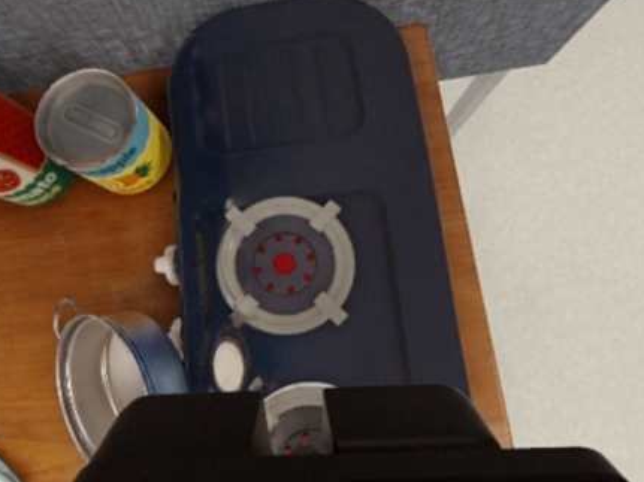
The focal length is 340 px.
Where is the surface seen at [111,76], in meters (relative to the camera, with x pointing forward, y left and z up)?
(0.209, 0.135, 0.104)

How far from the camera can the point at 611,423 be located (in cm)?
88.1

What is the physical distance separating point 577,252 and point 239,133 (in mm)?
1014

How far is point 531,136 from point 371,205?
978mm

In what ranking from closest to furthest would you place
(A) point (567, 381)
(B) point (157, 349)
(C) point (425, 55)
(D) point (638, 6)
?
1. (B) point (157, 349)
2. (C) point (425, 55)
3. (A) point (567, 381)
4. (D) point (638, 6)

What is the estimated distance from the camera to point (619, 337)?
0.913 m

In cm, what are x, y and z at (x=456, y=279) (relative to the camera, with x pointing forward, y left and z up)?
(24.6, -9.0, -2.7)

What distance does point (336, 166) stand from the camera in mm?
210

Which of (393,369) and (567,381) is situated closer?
(393,369)

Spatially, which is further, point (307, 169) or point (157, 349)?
point (307, 169)

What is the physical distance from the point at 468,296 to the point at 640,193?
3.386ft

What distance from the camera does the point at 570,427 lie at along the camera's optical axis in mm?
877

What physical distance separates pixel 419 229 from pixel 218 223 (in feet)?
0.392

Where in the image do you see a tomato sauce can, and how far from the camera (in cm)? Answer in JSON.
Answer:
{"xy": [11, 163], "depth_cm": 20.0}

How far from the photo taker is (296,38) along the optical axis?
0.225m

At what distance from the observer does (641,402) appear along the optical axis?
89.1 centimetres

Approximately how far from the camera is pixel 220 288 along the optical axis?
196 mm

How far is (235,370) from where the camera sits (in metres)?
0.187
